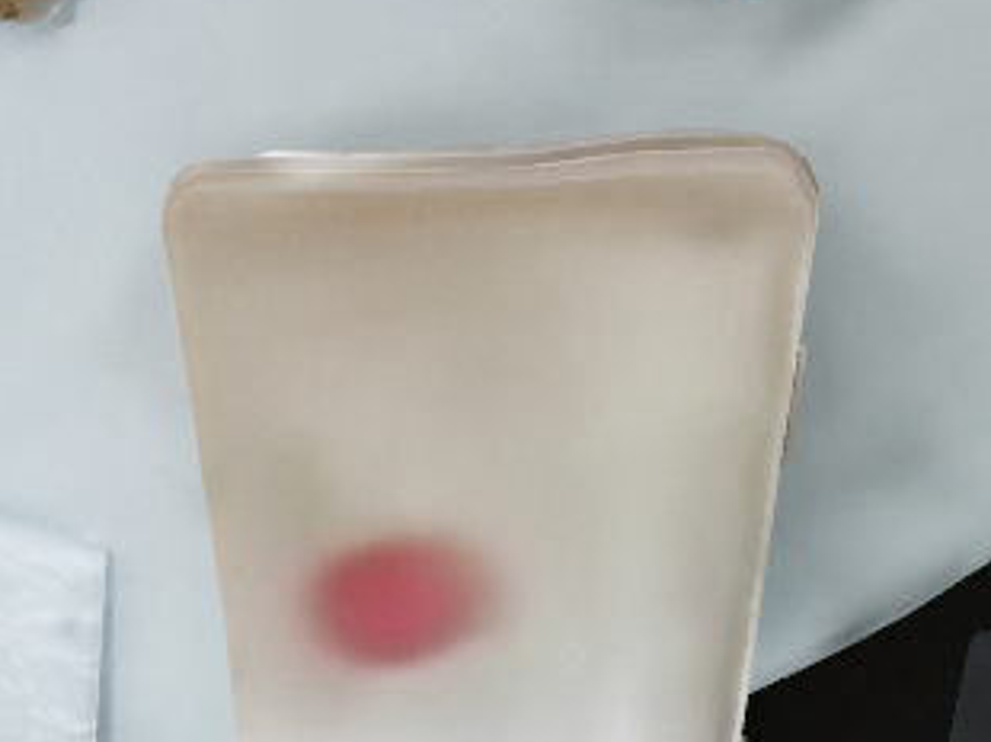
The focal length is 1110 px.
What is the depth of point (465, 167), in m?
0.12
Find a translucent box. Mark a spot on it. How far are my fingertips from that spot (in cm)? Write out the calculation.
Where the fingertips would meet: at (454, 696), depth ≈ 10.2 cm
Translucent box: at (426, 388), depth ≈ 12.6 cm
Ahead = object depth − fingertip depth = 12.6 − 10.2 = 2.4 cm
Right of the fingertips ≈ -0.1 cm
Down from the fingertips ≈ -2.9 cm
Distance = √(ahead² + right² + down²) = √(2.4² + (-0.1)² + (-2.9)²) = 3.8 cm
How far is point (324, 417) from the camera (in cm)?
13.0
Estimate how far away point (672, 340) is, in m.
0.12
